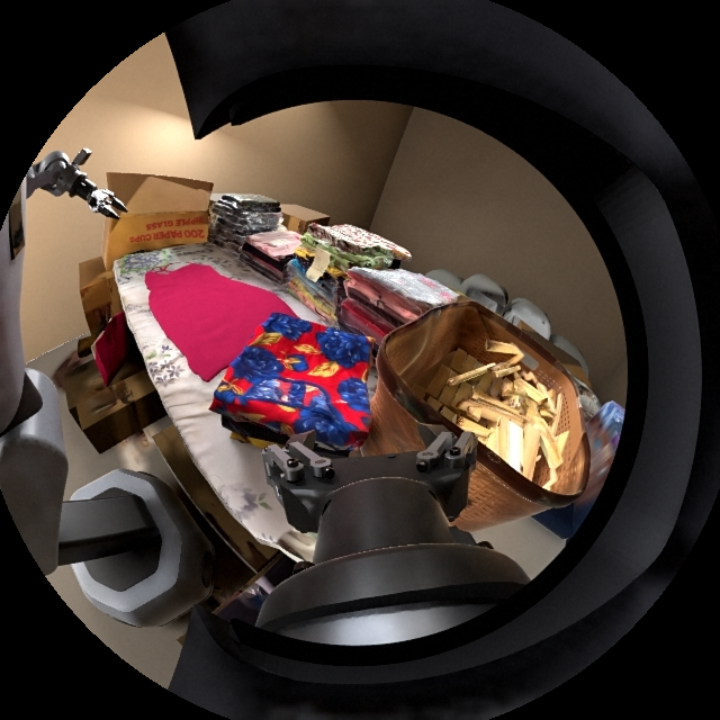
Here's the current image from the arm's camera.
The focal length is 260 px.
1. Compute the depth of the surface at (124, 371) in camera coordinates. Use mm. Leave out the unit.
941
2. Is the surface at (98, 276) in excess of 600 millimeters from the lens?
yes
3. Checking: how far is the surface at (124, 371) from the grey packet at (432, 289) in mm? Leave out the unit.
1417
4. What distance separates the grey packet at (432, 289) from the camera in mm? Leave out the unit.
672
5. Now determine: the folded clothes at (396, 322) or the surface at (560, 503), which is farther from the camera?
folded clothes at (396, 322)
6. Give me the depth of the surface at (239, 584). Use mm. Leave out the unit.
641
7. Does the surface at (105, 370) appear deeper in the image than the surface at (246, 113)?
yes
